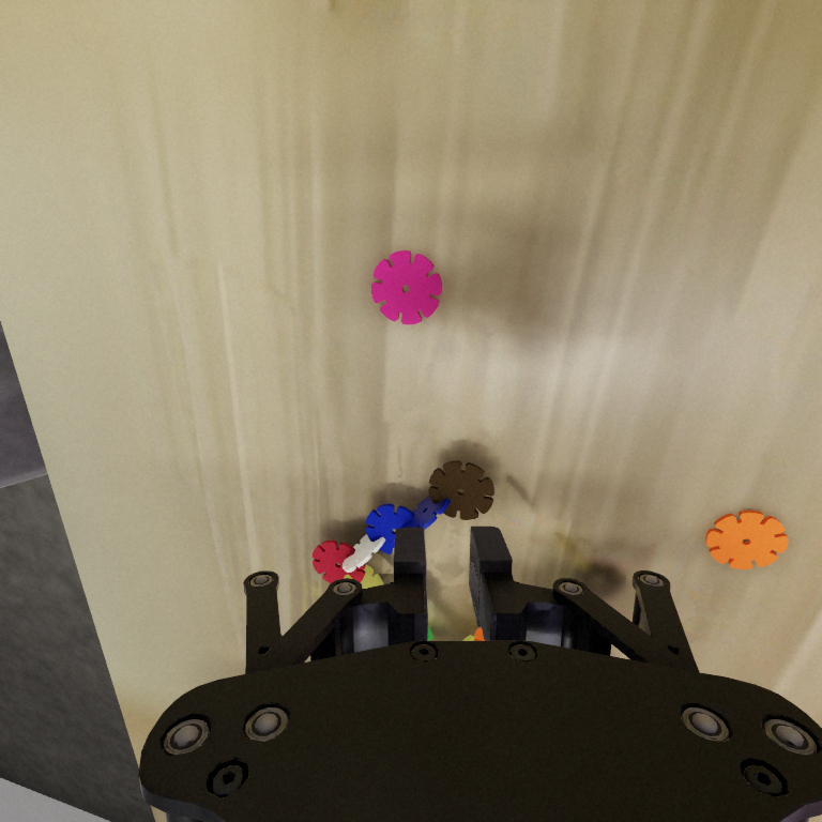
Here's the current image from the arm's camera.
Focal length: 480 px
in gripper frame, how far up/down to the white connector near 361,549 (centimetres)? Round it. 6 centimetres down
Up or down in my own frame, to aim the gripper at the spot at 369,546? down
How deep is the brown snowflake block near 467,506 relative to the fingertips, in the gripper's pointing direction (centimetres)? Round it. about 10 centimetres
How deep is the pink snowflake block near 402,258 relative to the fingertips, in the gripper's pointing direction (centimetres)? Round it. about 10 centimetres
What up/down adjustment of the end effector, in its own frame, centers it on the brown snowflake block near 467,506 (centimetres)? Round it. 3 centimetres down
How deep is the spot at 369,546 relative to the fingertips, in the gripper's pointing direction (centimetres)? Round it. about 12 centimetres
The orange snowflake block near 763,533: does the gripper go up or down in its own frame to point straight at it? down
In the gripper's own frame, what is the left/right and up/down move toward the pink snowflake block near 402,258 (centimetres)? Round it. 1 centimetre left, then 9 centimetres up
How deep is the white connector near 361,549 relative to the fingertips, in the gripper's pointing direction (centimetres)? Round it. about 12 centimetres
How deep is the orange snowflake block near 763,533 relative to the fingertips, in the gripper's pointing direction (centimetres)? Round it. about 8 centimetres
